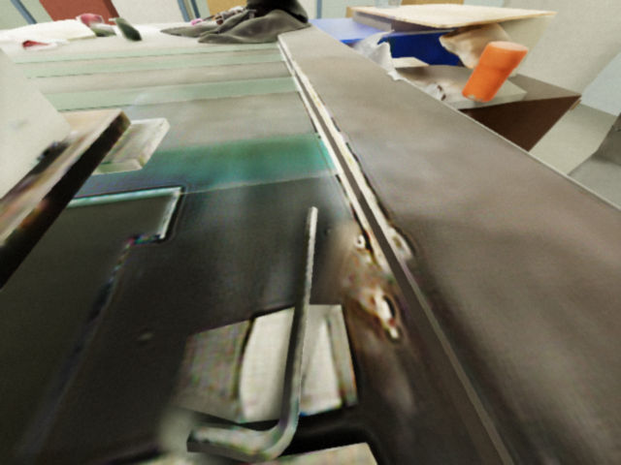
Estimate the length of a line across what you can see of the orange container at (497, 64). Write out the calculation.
Physical size ≈ 6.0 cm
Edges: (478, 59), (506, 80)
Size in pixels = √((506 − 478)² + (80 − 59)²) = 35 px
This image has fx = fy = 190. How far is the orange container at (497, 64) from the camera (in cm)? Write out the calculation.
Distance = focal length × physical size ÷ size in pixels = 190 × 6.0 ÷ 35 = 32.6 cm
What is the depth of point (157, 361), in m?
0.06
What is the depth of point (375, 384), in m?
0.06
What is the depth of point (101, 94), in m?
0.22
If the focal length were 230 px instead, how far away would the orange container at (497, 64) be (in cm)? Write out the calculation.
Distance = focal length × physical size ÷ size in pixels = 230 × 6.0 ÷ 35 = 39.4 cm
